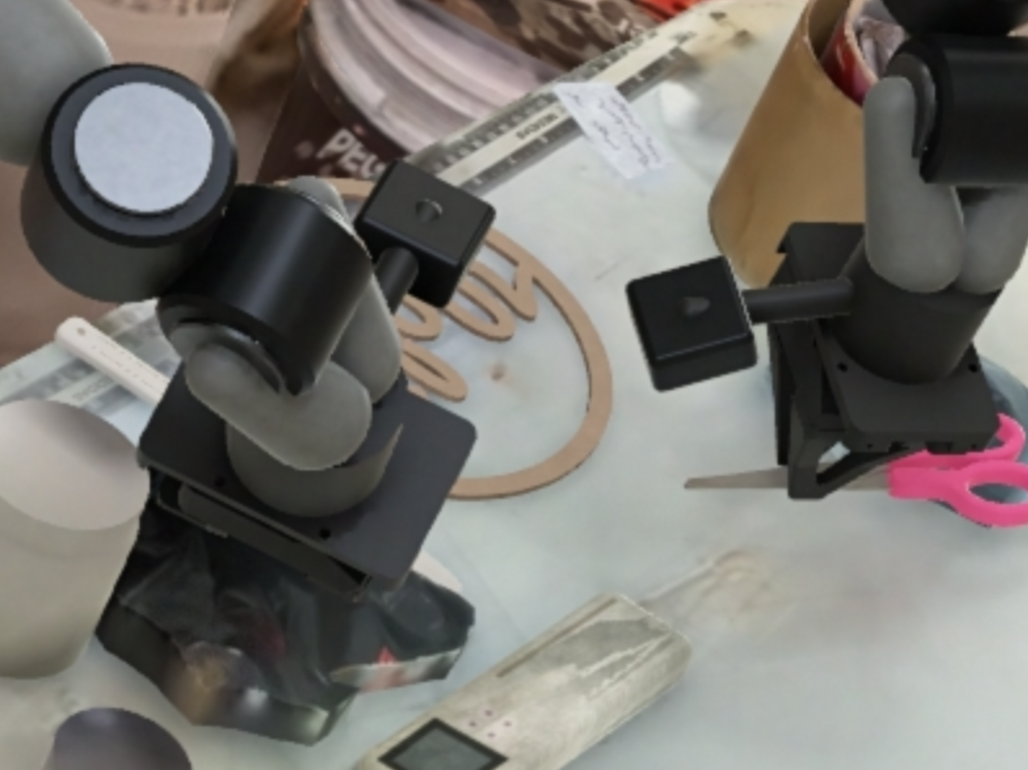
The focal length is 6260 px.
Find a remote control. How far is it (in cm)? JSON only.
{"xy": [572, 711], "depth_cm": 239.0}
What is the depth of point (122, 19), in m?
3.586
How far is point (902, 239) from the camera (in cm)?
236.5
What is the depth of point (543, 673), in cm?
240.5
